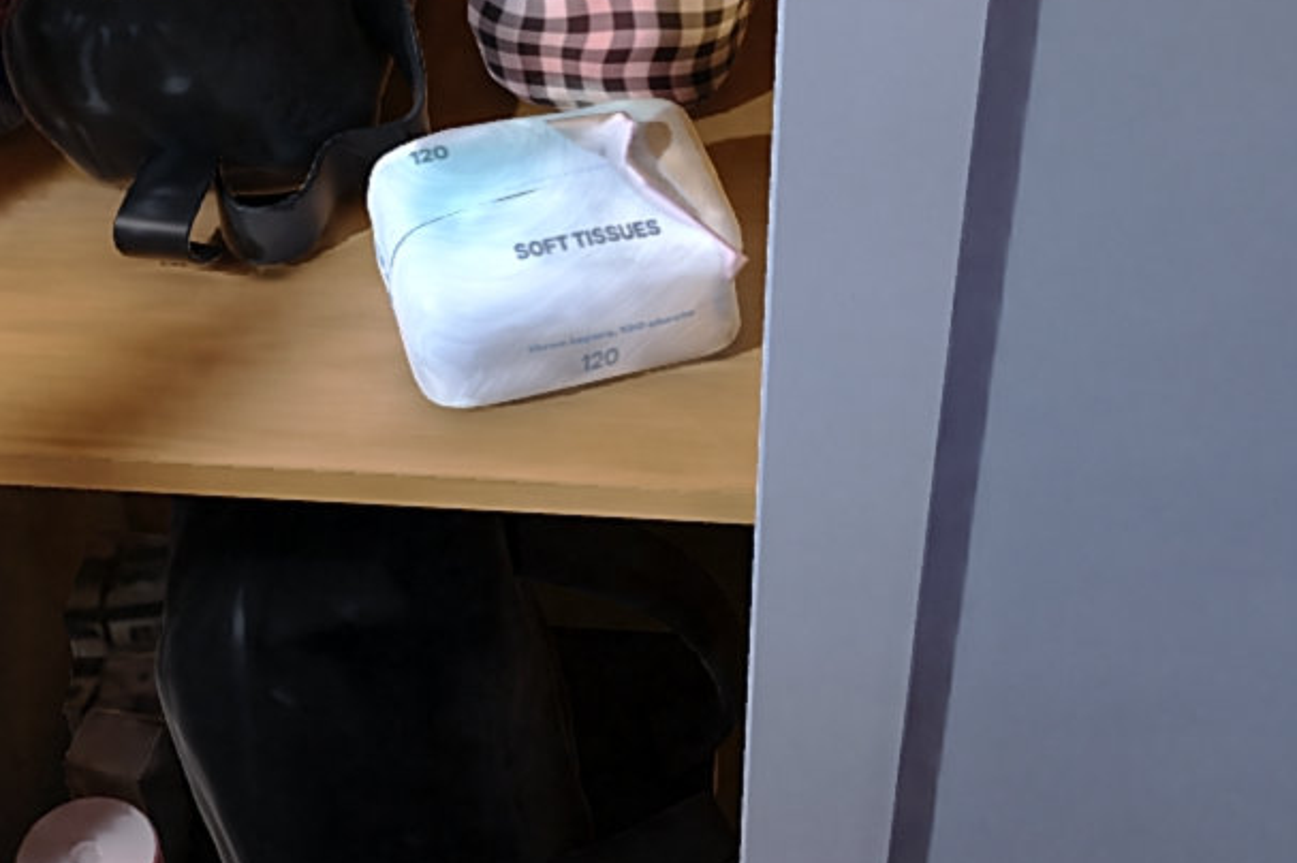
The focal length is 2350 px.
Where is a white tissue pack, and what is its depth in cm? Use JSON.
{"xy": [509, 250], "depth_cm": 93.8}
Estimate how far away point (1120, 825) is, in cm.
90.4
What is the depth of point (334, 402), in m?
0.97
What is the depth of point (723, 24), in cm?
106.6
